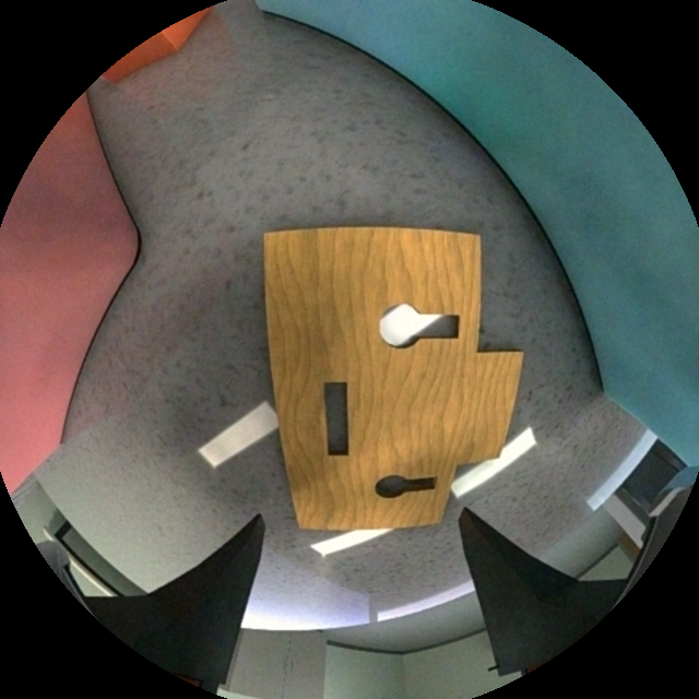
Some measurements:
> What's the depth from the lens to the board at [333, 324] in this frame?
About 3.2 inches.
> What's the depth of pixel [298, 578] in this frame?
About 5.0 inches.
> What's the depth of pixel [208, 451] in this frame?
About 3.9 inches.
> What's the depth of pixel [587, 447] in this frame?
About 4.0 inches.
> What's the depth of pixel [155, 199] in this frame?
About 2.8 inches.
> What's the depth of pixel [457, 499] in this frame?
About 4.2 inches.
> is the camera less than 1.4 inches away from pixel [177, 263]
Nope.
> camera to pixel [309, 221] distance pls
About 3.0 inches.
